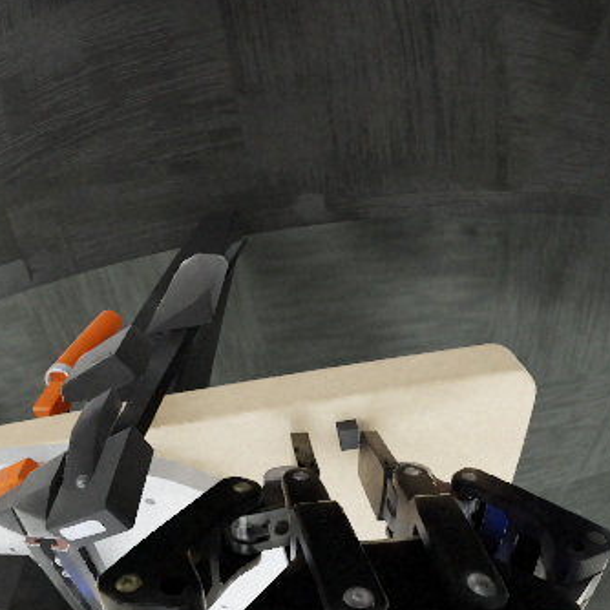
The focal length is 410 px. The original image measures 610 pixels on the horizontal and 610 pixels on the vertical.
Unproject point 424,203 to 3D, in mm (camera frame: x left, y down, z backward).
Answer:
(-273, -242, -901)

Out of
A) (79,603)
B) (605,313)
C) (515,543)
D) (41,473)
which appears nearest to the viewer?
(515,543)

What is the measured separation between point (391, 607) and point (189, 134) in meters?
0.89

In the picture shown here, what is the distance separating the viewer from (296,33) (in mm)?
726

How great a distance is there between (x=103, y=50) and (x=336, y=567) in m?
0.98

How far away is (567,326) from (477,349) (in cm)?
113.9

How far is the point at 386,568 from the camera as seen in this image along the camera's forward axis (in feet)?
0.25

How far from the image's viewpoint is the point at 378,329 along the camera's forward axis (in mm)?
1031

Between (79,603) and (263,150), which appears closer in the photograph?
(79,603)

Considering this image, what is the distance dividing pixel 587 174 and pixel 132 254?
1.16m

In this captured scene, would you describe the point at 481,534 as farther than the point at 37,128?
No

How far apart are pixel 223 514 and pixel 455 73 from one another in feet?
3.16

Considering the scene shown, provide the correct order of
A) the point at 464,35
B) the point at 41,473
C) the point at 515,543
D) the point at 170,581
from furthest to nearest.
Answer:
the point at 464,35 > the point at 41,473 > the point at 515,543 > the point at 170,581

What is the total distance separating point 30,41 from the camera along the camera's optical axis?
64.5cm

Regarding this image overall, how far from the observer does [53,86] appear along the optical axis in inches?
27.74

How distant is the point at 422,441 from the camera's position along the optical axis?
0.566ft

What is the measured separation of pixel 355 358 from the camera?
1063mm

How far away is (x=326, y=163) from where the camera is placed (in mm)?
851

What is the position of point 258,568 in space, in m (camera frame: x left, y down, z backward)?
(0.025, 0.146, -0.192)

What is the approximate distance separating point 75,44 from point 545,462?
1966mm

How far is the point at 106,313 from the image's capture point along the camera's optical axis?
27.2 centimetres

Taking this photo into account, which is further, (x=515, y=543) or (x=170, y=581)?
(x=515, y=543)

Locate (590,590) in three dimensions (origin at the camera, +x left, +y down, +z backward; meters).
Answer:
(-0.081, 0.071, -0.071)
